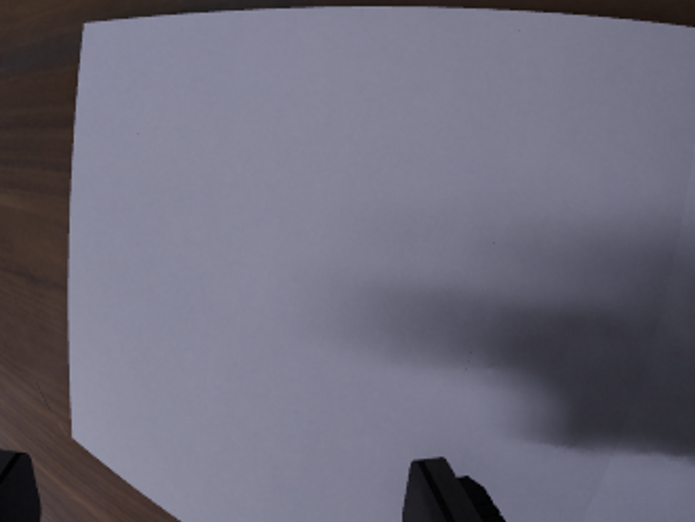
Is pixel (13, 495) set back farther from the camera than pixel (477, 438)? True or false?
False
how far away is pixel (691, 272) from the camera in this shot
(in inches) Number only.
4.5
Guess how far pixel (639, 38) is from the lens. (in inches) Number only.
4.3
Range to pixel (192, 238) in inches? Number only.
7.4
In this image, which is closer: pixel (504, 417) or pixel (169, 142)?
pixel (504, 417)
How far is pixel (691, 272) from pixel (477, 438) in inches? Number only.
2.9
